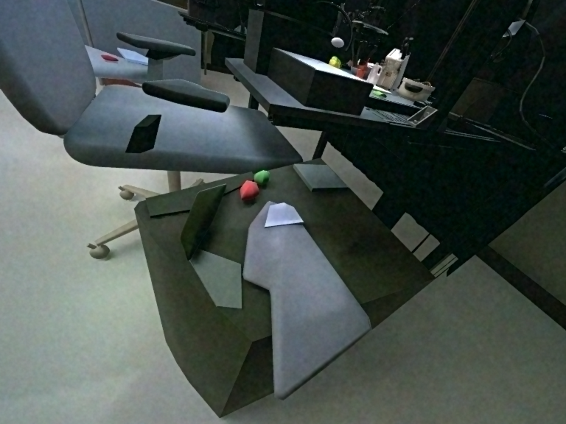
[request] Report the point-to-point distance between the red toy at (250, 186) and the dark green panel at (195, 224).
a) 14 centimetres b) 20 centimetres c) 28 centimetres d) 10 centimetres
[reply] a
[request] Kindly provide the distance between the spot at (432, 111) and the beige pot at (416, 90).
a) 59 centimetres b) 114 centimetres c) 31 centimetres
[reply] a
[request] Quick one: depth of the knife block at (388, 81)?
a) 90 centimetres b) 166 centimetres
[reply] a
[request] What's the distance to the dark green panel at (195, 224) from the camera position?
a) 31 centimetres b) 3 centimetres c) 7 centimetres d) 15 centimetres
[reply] a
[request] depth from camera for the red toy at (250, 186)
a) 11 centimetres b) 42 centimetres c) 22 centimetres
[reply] b
